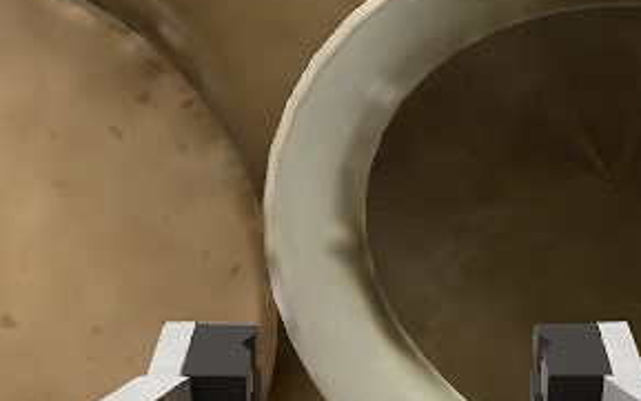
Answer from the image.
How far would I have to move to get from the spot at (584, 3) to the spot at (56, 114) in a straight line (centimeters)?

The Euclidean distance from the spot at (584, 3) to the spot at (56, 114) measures 21.9cm.

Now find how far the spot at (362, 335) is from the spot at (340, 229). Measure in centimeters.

The real-world distance between the spot at (340, 229) and the spot at (362, 335) is approximately 2.1cm.

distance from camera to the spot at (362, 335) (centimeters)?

The spot at (362, 335) sits 22.1cm from the camera.

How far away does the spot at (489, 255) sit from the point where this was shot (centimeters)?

The image puts the spot at (489, 255) at a depth of 27.2cm.

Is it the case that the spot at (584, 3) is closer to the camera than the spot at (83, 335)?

Yes.

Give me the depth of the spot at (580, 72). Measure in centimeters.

The spot at (580, 72) has a depth from the camera of 25.7cm.

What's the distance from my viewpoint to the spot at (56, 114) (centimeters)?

The image puts the spot at (56, 114) at a depth of 37.9cm.

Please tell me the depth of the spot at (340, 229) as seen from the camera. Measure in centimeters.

The spot at (340, 229) appears at a camera distance of 21.6cm.

